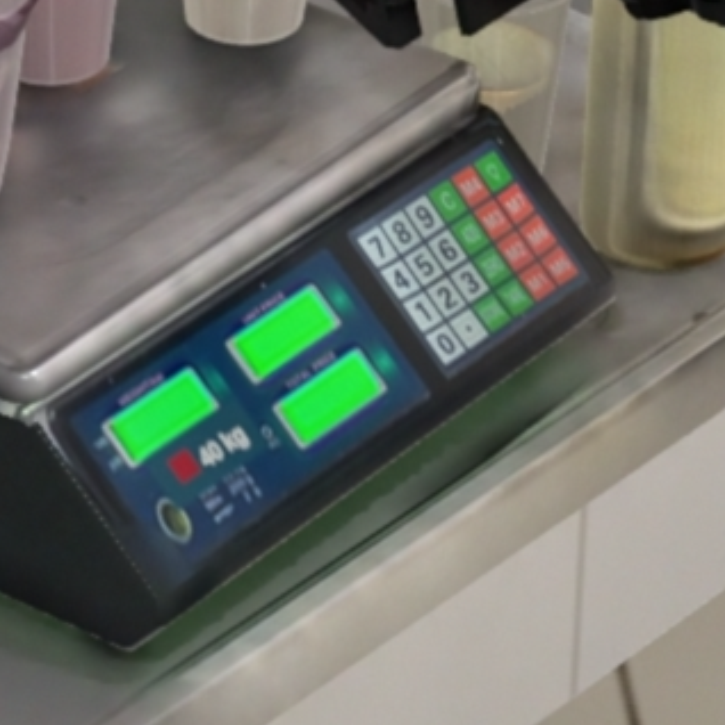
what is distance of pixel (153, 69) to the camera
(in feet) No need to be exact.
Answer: 8 feet
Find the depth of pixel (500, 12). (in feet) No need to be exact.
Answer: 8 feet
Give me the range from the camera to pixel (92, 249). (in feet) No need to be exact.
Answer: 8 feet
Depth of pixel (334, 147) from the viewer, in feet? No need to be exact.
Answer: 8 feet
